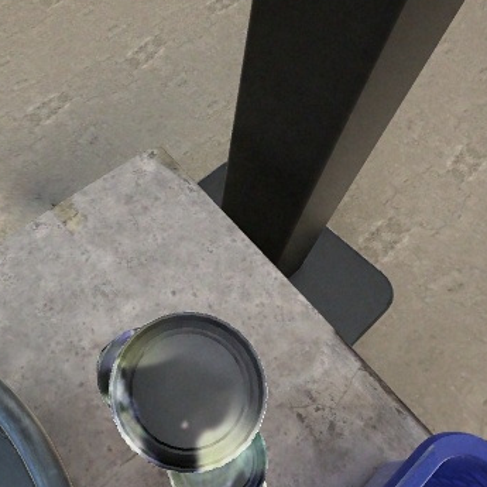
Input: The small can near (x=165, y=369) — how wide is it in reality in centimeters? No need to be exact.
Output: 5 centimeters
